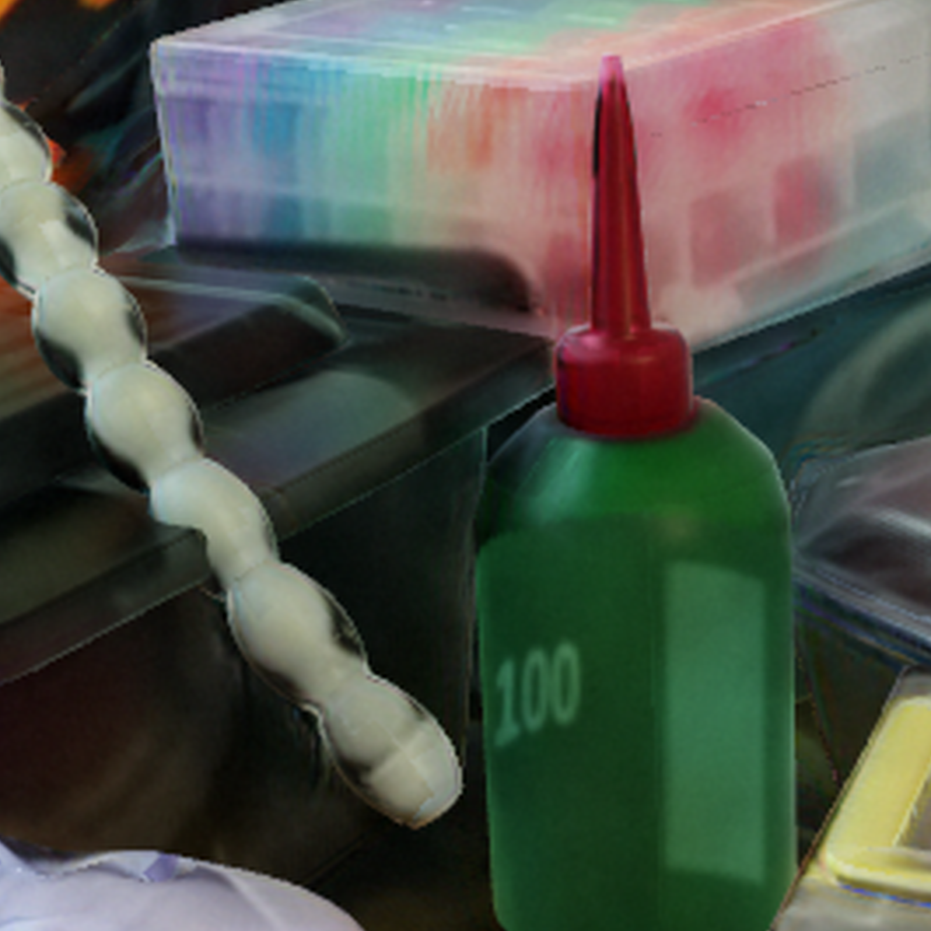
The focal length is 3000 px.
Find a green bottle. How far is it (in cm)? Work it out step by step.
Pixel: (659, 799)
Opposite edges: (483, 694), (793, 684)
Size in the image = sqrt((793 - 483)**2 + (694 - 684)**2) = 310 px
Physical size ~ 4.6 cm
Depth = focal length * physical size / size in the image = 3000 * 4.6 / 310 = 44.5 cm
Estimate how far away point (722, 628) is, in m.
0.432
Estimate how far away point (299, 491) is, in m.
0.414
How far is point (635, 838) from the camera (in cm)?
44.0
